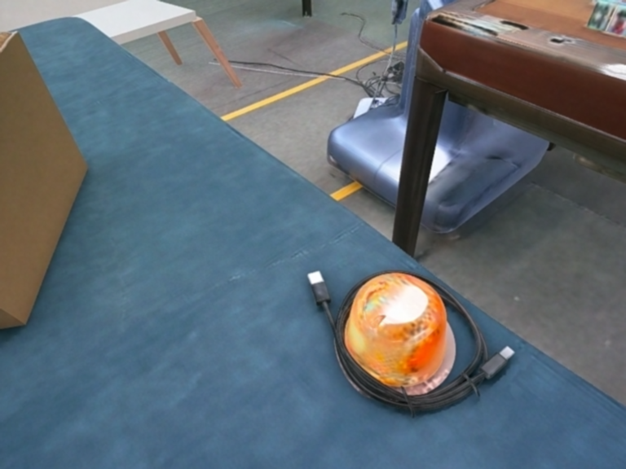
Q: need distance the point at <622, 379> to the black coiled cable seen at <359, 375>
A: 109.3 cm
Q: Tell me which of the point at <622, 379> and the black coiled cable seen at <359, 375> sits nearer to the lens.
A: The black coiled cable seen at <359, 375>
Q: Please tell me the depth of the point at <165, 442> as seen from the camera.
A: 27.3 cm
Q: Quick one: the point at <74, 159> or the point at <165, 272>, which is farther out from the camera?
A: The point at <74, 159>
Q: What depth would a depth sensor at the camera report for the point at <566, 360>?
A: 107.3 cm
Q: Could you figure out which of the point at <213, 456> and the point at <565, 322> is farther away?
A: The point at <565, 322>
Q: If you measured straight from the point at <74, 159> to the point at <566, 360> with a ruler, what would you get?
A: 120.0 cm
